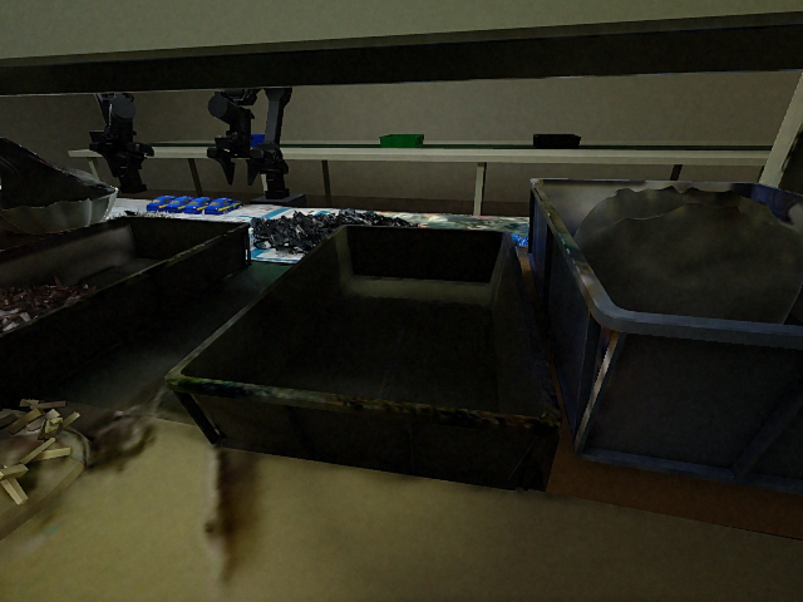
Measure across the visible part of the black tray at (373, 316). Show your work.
Actual span ≈ 29.5 cm
Edges: (230, 319), (548, 366)
Span in pixels = sqrt((548 - 230)^2 + (366 - 319)^2) = 321 px
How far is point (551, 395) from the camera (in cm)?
25.8
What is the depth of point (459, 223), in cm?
94.8
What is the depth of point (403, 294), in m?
0.598
